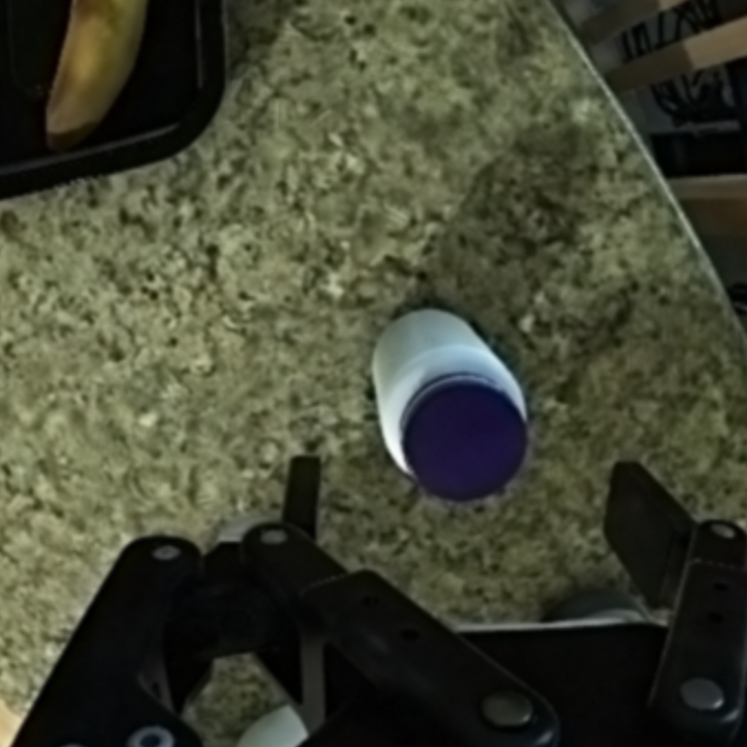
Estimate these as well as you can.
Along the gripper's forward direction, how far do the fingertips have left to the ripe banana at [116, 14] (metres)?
~0.106 m
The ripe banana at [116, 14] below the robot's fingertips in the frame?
no
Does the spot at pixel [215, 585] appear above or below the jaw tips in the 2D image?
below
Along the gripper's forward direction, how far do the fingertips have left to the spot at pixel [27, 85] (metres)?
~0.131 m
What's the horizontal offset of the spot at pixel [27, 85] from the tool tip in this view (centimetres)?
left by 17.4 cm
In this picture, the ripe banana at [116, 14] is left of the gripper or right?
left
